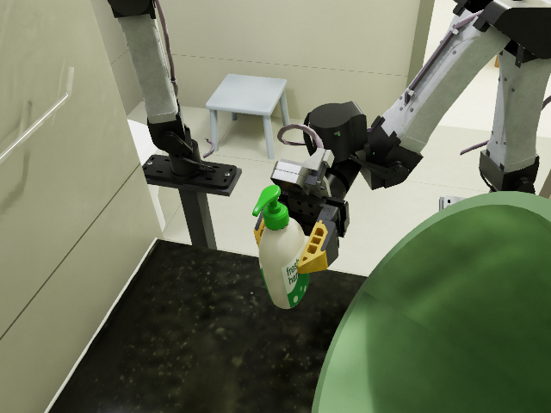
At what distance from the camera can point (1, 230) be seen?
1.682 feet

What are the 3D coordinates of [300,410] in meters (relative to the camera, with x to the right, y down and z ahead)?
(0.035, 0.276, 0.616)

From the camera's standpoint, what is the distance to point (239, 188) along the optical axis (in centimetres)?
210.2

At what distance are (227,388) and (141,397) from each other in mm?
119

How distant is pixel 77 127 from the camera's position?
60.8 cm

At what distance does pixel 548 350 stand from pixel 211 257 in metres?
0.54

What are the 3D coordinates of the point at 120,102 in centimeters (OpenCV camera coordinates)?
(-23.2, -15.5, 69.0)

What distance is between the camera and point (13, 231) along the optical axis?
1.737 feet

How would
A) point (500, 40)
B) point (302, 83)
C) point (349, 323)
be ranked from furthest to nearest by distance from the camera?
point (302, 83) > point (500, 40) > point (349, 323)

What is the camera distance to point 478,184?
2050 millimetres

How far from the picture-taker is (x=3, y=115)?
492 mm

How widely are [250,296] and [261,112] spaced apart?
4.766 ft

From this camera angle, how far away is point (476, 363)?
0.52 meters

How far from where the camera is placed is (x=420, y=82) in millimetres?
595

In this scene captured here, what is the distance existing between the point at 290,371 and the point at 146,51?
0.56 metres

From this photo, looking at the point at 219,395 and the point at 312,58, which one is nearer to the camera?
the point at 219,395

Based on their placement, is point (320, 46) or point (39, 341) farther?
point (320, 46)
